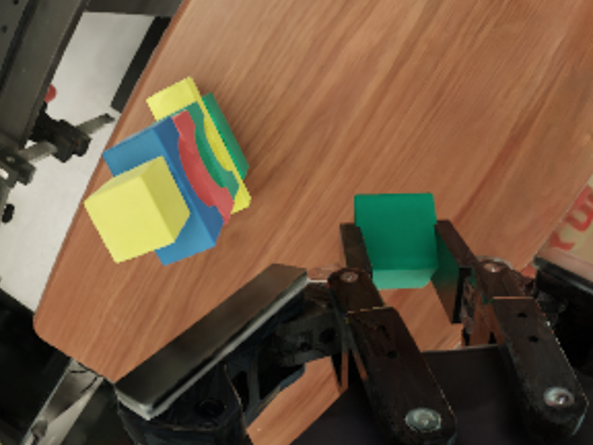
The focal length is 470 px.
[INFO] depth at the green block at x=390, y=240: 6.2 inches
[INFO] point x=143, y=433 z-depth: 3.0 inches
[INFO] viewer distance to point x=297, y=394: 16.5 inches
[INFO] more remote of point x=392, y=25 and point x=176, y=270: point x=176, y=270
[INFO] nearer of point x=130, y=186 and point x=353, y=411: point x=353, y=411
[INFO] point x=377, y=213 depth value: 6.4 inches
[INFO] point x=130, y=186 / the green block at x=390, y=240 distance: 3.8 inches
